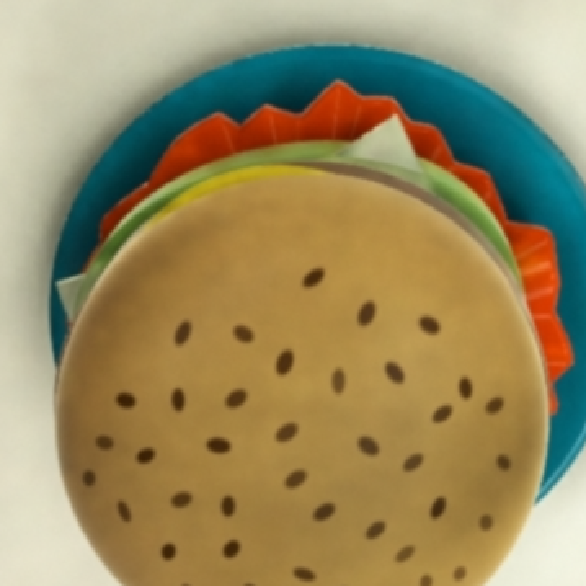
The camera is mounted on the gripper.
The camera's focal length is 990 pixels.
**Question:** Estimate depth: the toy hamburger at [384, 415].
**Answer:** 11.3 cm.

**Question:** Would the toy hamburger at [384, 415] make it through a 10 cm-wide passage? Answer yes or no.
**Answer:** Yes.

